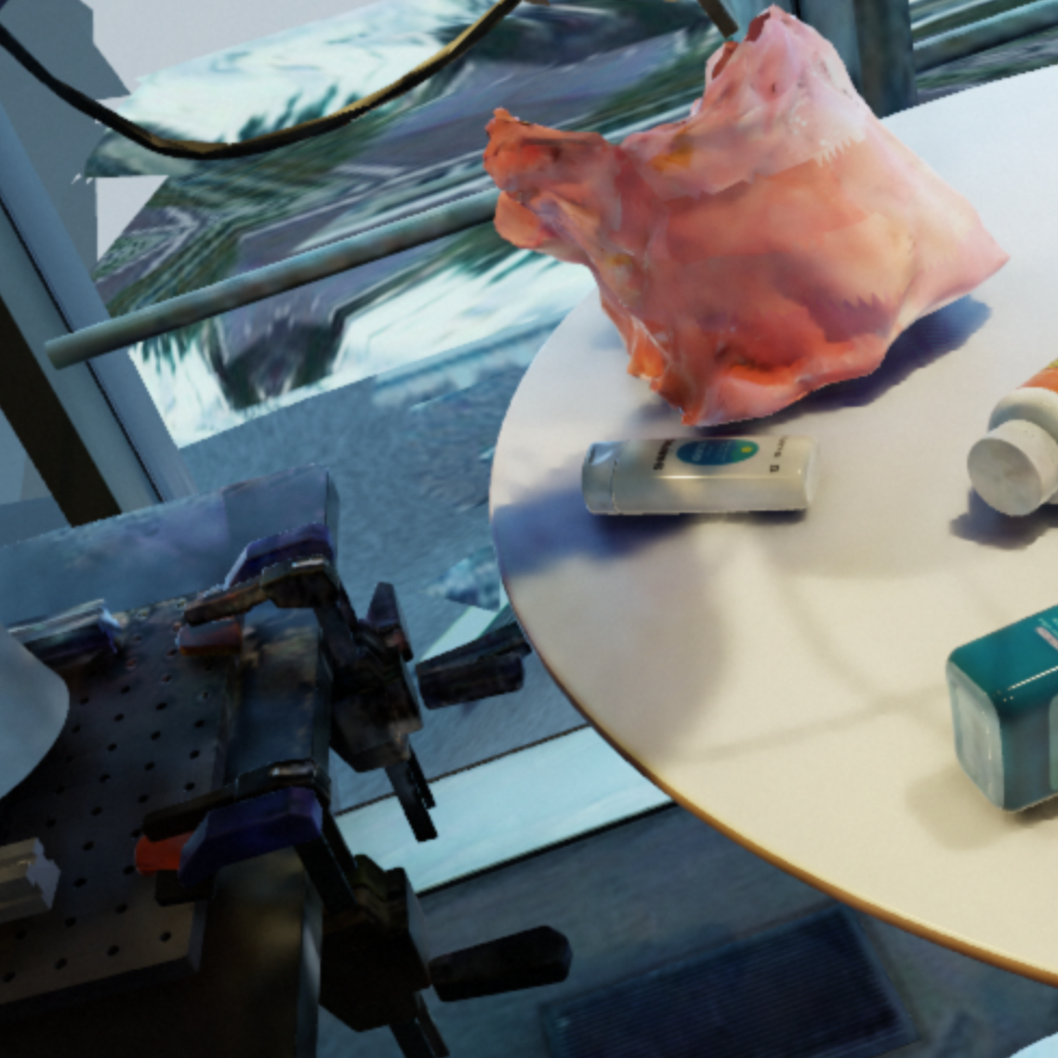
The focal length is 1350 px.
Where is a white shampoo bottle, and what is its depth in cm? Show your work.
Location: (758, 477)
Edge pixels: (612, 476), (819, 472)
Apparent size = sqrt((819 - 612)^2 + (476 - 472)^2) = 207 px
True size: about 10.2 cm
Depth = focal length * true size / apparent size = 1350 * 10.2 / 207 = 66.5 cm
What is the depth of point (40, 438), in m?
1.499
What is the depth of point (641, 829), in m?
1.988
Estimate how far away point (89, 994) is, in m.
0.613
